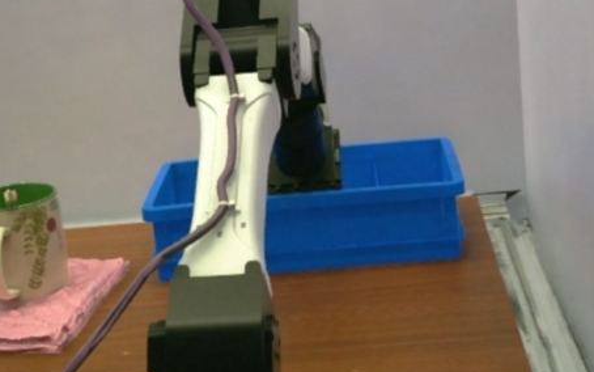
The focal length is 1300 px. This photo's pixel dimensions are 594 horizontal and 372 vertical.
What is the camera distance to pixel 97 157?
168.4cm

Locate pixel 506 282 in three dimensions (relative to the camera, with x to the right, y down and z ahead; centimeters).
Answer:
(22.1, 10.1, 138.4)

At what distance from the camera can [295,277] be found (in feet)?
4.629

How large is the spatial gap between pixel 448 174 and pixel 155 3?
0.434 metres

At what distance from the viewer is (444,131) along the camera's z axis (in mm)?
1654

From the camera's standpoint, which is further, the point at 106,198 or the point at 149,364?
the point at 106,198

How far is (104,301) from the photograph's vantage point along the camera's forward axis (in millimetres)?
1394

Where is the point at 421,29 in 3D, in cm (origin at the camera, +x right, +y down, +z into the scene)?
(15.5, -19.4, 161.9)

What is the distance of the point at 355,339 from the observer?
123.2 centimetres

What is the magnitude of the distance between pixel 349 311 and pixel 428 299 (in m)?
0.080

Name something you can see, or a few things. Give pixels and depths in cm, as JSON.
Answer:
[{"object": "mug", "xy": [8, 244], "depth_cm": 136.7}, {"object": "blue compartment box", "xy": [395, 181], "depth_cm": 158.5}]

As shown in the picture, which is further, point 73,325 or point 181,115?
point 181,115

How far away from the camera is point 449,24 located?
161.6cm

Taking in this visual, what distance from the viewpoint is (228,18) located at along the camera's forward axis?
43.74 inches

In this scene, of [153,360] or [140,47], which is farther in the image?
[140,47]

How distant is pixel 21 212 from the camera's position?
4.473ft

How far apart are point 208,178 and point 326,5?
0.692 m

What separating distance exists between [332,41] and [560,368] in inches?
23.80
